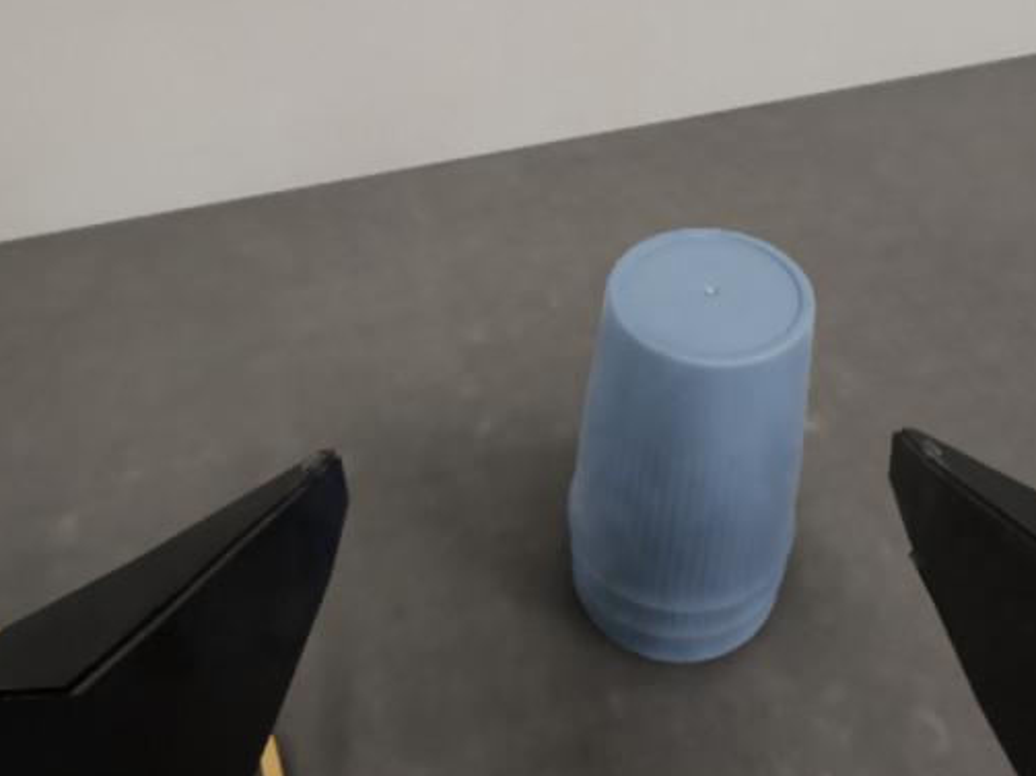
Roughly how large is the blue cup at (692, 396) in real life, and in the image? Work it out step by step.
True span ~ 12.6 cm
Opposite edges: (672, 611), (709, 228)
Span in the image = sqrt((709 - 672)**2 + (611 - 228)**2) = 385 px
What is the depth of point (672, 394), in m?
0.202
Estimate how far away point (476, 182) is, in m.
0.508
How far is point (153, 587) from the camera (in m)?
0.086
